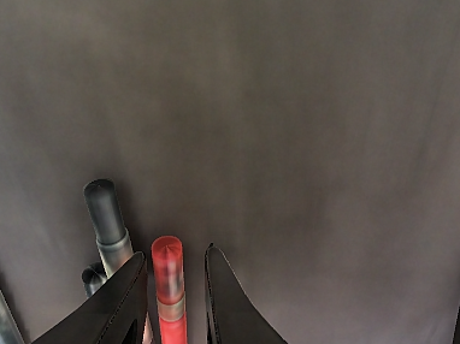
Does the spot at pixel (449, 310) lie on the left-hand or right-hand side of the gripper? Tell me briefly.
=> The lateral correction needed for the spot at pixel (449, 310) is to the right.
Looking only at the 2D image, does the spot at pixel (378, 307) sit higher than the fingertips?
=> No.
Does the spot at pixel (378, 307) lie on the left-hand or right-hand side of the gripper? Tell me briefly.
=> The lateral correction needed for the spot at pixel (378, 307) is to the right.
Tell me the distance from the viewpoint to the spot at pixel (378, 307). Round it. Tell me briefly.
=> The spot at pixel (378, 307) is at a depth of 12 cm.
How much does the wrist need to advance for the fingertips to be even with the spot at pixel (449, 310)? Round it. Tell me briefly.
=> The gripper's remaining advance to be level with the spot at pixel (449, 310) is 1 cm.
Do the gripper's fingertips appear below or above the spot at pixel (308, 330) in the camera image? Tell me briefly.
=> In the camera image, the gripper's fingertips are above the spot at pixel (308, 330).
